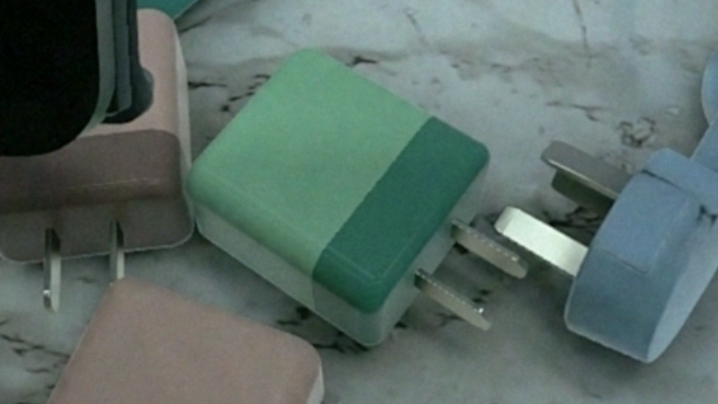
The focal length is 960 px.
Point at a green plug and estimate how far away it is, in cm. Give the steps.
Pixel: (288, 172)
Edges: (301, 302), (431, 114)
Size in the image = sqrt((431 - 301)^2 + (302 - 114)^2) = 229 px
True size ≈ 4.4 cm
Depth = focal length * true size / size in the image = 960 * 4.4 / 229 = 18.4 cm
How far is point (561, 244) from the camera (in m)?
0.18
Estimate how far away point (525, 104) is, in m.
0.21
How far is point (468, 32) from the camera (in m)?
0.23
